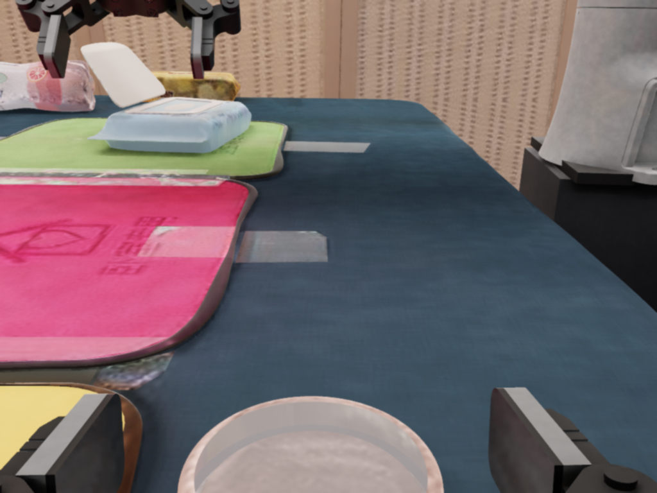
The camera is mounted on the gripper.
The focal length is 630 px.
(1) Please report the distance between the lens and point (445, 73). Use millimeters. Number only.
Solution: 1301
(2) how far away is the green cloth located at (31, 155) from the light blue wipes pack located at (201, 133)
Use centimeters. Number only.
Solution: 16
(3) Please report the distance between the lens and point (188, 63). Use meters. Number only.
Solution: 1.32
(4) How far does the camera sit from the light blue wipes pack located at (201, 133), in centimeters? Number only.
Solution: 60
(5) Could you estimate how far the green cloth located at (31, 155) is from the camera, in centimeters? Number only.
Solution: 59
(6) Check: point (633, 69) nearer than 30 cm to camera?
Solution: No.
